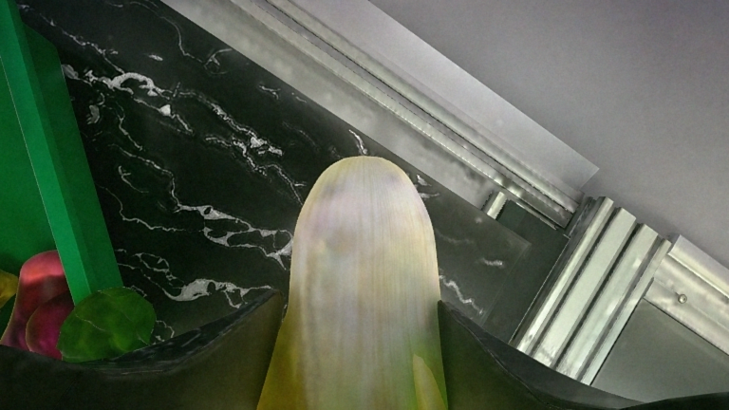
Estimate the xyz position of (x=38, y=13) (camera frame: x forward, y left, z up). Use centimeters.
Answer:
(24.5, 23.4, 13.7)

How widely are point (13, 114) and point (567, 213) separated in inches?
18.86

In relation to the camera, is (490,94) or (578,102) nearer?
(578,102)

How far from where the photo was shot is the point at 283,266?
0.929 ft

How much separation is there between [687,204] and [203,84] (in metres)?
0.435

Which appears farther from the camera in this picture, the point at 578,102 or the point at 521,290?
the point at 521,290

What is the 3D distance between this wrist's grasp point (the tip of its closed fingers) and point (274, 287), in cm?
16.3

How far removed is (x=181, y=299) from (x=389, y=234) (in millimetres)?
220

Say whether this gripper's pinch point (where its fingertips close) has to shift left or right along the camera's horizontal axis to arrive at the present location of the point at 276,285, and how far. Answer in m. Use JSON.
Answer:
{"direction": "left", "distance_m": 0.072}

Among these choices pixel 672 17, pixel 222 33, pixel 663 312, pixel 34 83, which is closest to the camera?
pixel 672 17

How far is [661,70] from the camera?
199mm

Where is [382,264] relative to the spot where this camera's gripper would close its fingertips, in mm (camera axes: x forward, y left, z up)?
(-14, -7, 14)

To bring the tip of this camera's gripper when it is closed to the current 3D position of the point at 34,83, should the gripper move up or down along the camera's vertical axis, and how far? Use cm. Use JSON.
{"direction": "up", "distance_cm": 10.5}

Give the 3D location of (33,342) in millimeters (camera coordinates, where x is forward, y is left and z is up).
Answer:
(211, 205, -85)

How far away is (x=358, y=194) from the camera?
0.136m

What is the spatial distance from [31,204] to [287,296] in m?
0.198

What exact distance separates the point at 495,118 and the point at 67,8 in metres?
0.356

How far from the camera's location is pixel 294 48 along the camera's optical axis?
0.997ft

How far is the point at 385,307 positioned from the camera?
0.124 meters

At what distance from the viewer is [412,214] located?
13.9cm

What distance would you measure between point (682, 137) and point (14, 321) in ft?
1.530

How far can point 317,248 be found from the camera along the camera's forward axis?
133mm

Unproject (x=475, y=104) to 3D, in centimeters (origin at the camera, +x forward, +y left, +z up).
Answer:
(32.6, -10.6, 9.6)

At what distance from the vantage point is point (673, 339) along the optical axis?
1.132 ft

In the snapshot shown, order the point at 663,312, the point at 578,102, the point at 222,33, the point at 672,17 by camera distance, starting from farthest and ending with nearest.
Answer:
the point at 663,312
the point at 222,33
the point at 578,102
the point at 672,17

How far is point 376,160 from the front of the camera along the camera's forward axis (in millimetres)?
150

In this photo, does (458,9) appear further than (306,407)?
Yes
